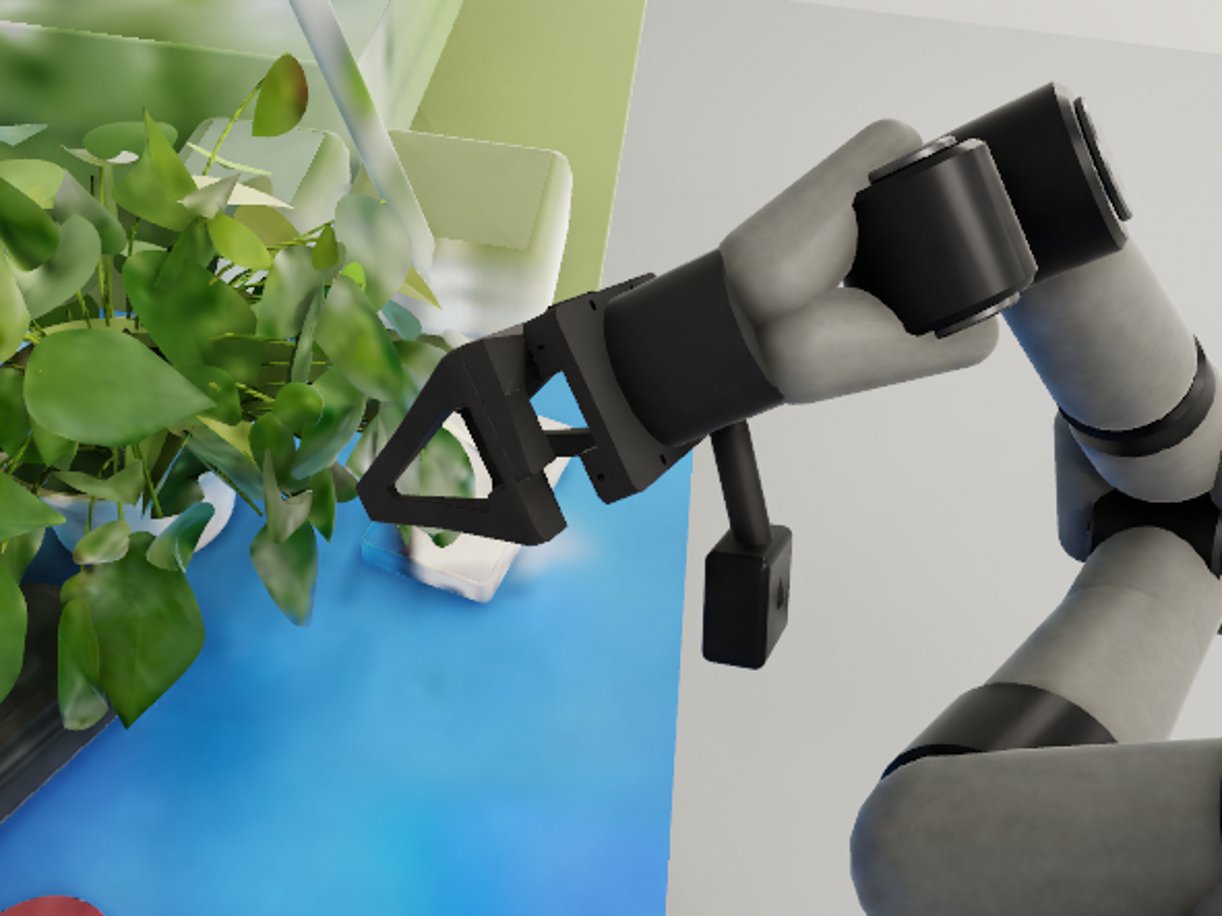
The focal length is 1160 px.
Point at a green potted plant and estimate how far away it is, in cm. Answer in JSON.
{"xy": [85, 447], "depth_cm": 75.8}
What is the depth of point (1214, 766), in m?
0.37
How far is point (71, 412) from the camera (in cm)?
60.9
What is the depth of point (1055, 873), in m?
0.38
